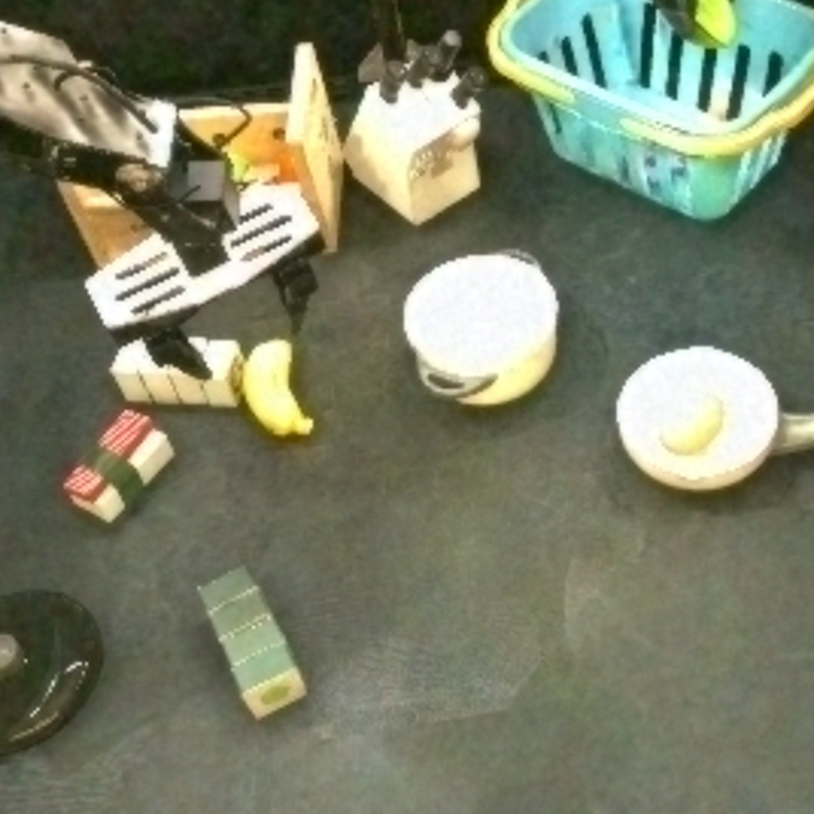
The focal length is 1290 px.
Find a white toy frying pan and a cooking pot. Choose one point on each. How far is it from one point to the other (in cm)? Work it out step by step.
White toy frying pan: at (763, 429), depth ≈ 93.2 cm
Cooking pot: at (508, 329), depth ≈ 101.7 cm
Difference in the image plane ≈ 20.4 cm
Depth difference = 101.7 − 93.2 = 8.5 cm
Distance = √(difference in the image plane² + depth difference²) = √(20.4² + 8.5²) = 22.1 cm
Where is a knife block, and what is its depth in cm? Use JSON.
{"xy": [384, 162], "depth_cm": 106.8}
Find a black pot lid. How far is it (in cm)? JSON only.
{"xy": [28, 657], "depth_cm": 84.4}
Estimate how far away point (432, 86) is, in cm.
102.6
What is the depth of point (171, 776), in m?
0.805
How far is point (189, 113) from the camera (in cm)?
110.5
